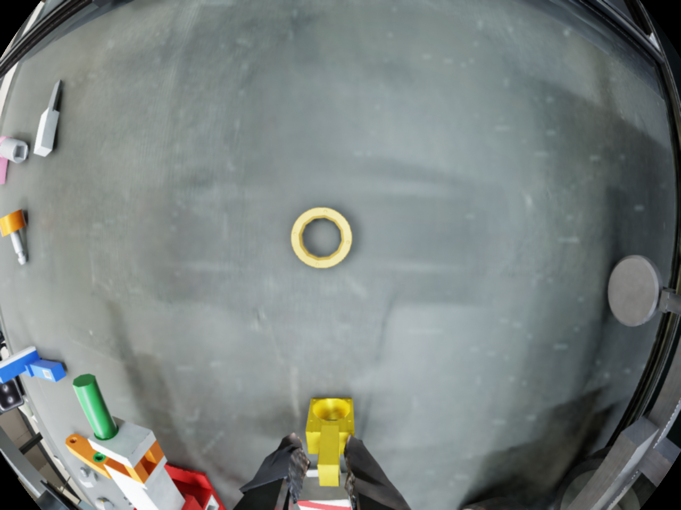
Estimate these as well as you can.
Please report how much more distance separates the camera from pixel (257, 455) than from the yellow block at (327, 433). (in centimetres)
approximately 3.6 centimeters
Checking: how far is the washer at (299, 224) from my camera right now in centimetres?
approximately 10.9 centimeters
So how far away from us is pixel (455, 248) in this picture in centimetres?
approximately 11.6 centimeters
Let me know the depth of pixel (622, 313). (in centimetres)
approximately 10.0 centimeters
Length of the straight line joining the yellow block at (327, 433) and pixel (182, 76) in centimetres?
approximately 18.7 centimeters
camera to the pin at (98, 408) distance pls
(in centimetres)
approximately 8.2 centimeters
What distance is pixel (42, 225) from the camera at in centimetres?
approximately 11.5 centimeters
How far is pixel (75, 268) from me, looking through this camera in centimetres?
approximately 11.9 centimeters
